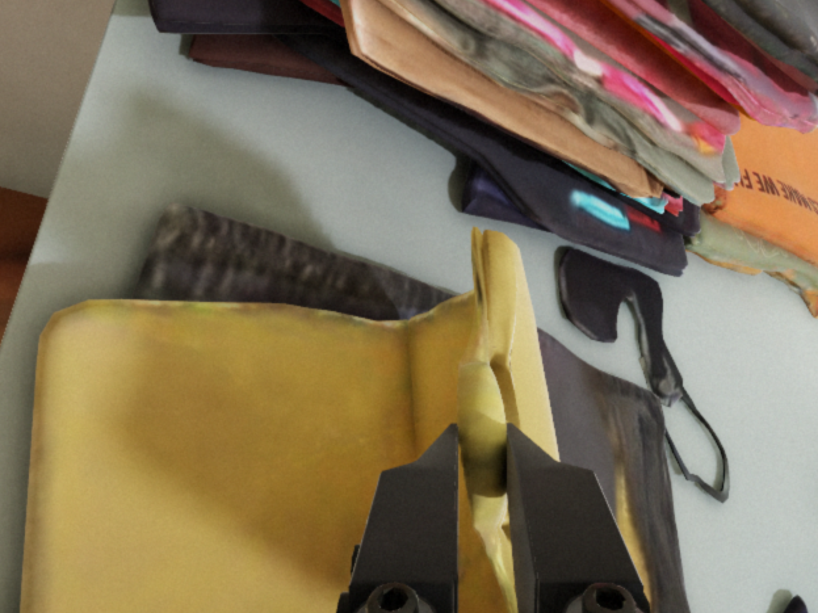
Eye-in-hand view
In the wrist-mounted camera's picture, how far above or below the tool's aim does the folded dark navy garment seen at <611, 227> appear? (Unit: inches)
Up by 0.7 inches
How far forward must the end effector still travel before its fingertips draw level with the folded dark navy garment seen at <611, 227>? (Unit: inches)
Around 9.9 inches
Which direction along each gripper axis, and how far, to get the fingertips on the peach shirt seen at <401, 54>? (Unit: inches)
Left by 1.1 inches, then up by 4.0 inches, then forward by 4.9 inches
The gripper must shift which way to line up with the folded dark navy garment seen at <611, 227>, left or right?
Right
